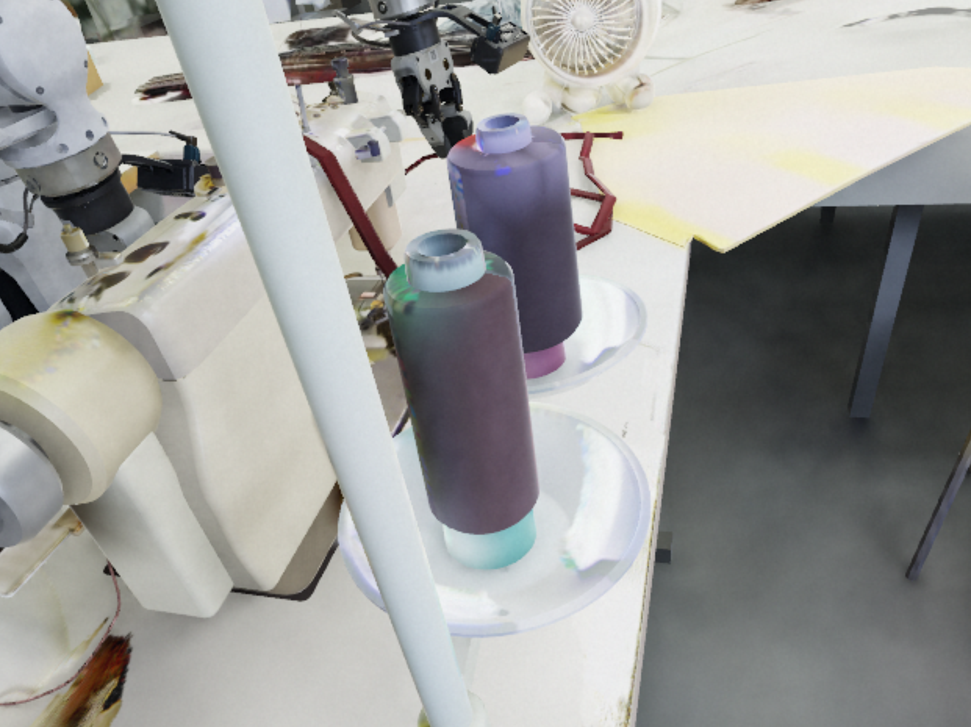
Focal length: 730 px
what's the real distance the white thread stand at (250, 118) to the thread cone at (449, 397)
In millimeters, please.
approx 129 millimetres
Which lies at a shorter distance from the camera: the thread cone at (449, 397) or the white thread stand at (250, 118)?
Pretty sure it's the white thread stand.
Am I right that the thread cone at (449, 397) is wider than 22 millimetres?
yep
